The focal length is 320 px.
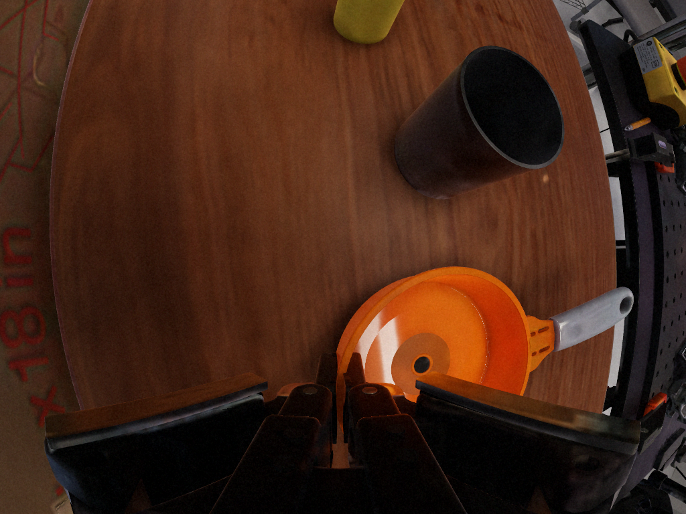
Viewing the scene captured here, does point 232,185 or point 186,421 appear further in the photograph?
point 232,185

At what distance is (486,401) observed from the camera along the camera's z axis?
0.06 m

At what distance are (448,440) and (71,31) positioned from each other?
1.000 ft

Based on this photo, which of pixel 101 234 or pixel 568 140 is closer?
pixel 101 234

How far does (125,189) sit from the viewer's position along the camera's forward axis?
0.12 m

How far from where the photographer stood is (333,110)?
13.4 cm

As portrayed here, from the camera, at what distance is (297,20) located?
13.0cm

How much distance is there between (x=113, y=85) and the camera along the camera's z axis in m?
0.12

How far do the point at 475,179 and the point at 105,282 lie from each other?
16.0 centimetres

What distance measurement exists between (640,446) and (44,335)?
1.492ft

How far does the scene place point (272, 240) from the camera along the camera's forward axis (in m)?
0.13

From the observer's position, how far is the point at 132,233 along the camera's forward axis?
0.12 m

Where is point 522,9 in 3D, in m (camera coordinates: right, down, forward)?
(0.130, -0.179, 0.154)

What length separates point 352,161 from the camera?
0.14 metres

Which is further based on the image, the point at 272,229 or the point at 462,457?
the point at 272,229

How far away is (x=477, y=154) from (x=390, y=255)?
0.209 ft

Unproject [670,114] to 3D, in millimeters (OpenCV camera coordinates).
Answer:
(343, -149, 180)
